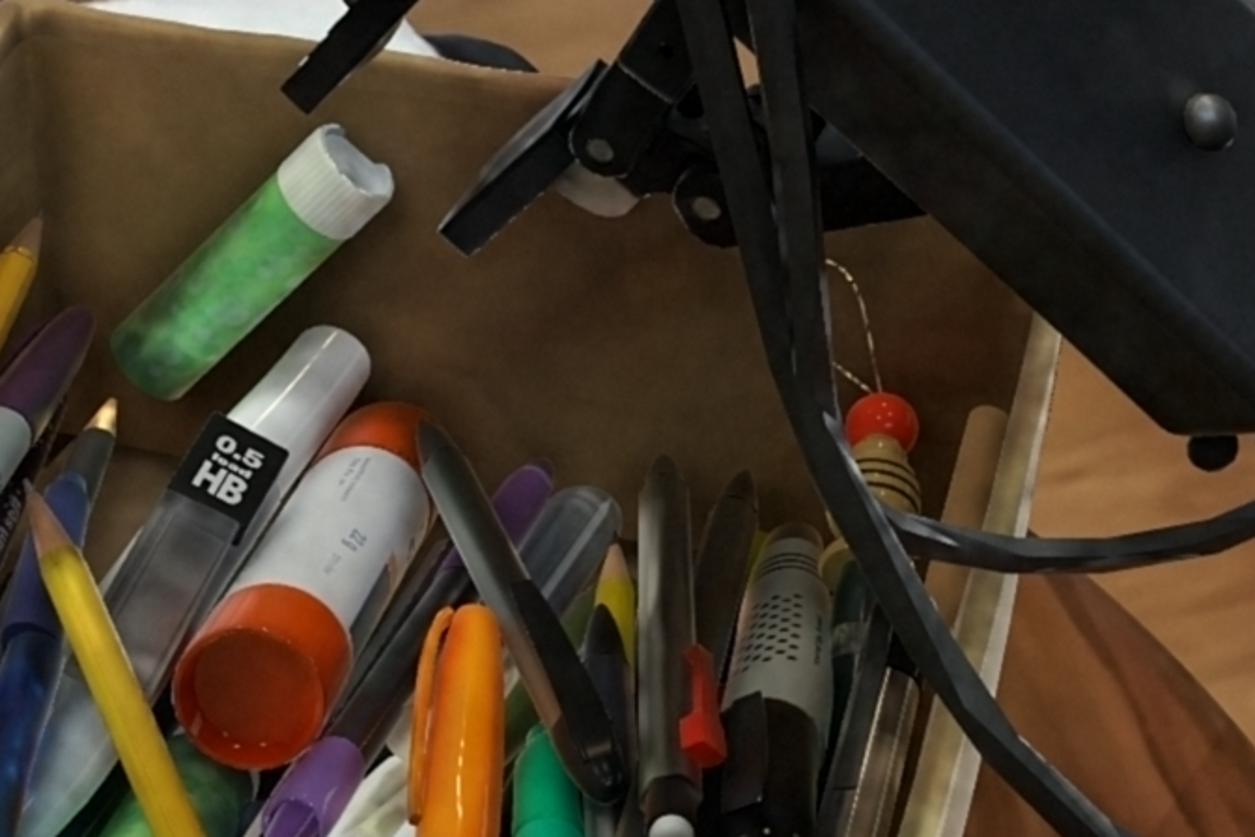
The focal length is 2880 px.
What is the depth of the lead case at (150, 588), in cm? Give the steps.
Real span: about 1.4 cm
Opposite edges: (118, 572), (195, 612)
Apparent span = sqrt((195 - 118)^2 + (612 - 572)^2) = 87 px
Distance = focal length * real span / apparent span = 2880 * 1.4 / 87 = 46.3 cm
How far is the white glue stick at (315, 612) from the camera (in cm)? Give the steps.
Real span: about 2.4 cm
Opposite edges: (241, 573), (367, 640)
Apparent span = sqrt((367 - 241)^2 + (640 - 573)^2) = 143 px
Distance = focal length * real span / apparent span = 2880 * 2.4 / 143 = 48.3 cm
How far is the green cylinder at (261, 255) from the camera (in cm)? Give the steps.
Real span: about 5.1 cm
Opposite edges: (173, 343), (362, 155)
Apparent span = sqrt((362 - 173)^2 + (343 - 155)^2) = 267 px
Distance = focal length * real span / apparent span = 2880 * 5.1 / 267 = 55.0 cm
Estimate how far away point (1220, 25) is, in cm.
30.6
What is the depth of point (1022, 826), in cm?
50.8
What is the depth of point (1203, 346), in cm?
29.8
